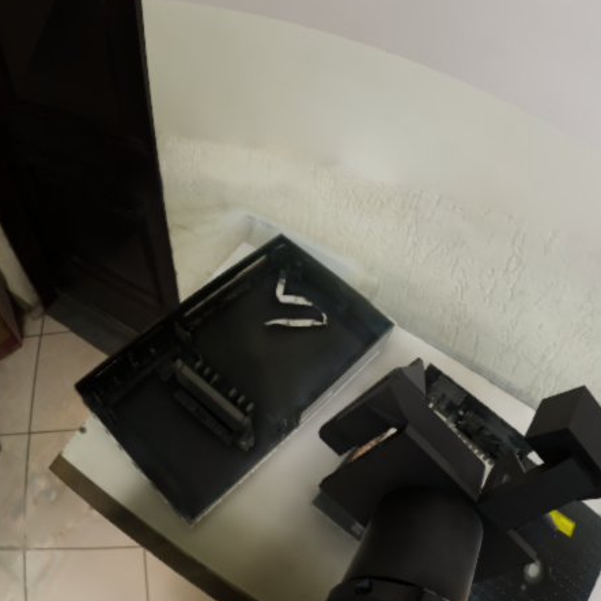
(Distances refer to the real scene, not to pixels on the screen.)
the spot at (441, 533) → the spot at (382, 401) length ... 7cm
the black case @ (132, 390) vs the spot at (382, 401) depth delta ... 27cm
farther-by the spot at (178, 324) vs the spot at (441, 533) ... 35cm
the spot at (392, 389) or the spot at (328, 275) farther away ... The spot at (328, 275)
